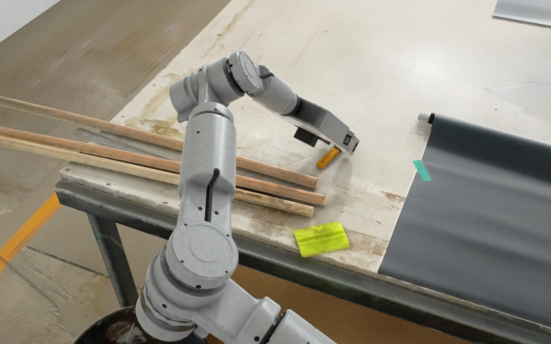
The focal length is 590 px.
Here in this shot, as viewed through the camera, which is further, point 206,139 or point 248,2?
point 248,2

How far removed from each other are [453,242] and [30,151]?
917 millimetres

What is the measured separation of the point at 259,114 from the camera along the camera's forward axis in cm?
141.0

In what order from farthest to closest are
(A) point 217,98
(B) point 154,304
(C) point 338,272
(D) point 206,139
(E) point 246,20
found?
(E) point 246,20
(C) point 338,272
(A) point 217,98
(D) point 206,139
(B) point 154,304

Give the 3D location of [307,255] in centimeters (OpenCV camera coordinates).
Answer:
(5.9, 15.5, 109.7)

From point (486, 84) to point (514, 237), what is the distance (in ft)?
1.637

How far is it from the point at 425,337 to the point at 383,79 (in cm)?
81.4

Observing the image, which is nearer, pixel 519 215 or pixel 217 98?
pixel 217 98

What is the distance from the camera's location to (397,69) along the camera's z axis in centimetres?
153.5

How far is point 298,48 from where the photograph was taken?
161.9 centimetres

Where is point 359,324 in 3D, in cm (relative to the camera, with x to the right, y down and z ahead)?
(25.8, 47.2, 183.9)

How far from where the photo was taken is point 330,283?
43.41 inches

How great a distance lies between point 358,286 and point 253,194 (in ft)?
0.904

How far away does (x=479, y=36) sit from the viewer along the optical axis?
1639 mm

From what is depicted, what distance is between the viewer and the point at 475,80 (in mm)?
1489

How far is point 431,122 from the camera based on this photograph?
4.439ft

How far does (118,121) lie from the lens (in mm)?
1405
